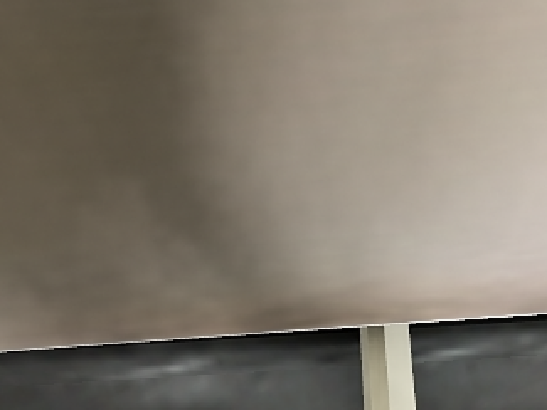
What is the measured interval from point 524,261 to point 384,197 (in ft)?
0.077

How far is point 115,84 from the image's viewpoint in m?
0.097

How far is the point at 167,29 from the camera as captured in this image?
9.2cm

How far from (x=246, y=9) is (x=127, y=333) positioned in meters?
0.057

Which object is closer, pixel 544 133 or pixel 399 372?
pixel 544 133

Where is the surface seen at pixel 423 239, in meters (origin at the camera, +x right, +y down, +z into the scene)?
(0.019, 0.004, 0.114)

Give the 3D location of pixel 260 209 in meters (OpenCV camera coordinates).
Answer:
(-0.002, 0.001, 0.110)

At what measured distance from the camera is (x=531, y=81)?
0.096m

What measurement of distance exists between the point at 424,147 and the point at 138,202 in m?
0.035

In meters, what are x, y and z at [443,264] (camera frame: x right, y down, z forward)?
(0.023, 0.008, 0.118)

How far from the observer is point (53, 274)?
11.9 centimetres

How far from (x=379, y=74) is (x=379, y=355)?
0.158 feet

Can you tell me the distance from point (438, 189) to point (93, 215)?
43 mm

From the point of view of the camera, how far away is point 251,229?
0.371 ft

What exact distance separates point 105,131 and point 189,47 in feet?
0.050

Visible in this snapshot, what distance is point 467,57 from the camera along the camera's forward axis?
94mm

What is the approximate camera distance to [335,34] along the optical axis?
0.302ft

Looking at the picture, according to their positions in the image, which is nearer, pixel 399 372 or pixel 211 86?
pixel 211 86

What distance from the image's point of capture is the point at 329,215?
4.38 inches

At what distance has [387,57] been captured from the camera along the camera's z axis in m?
0.094
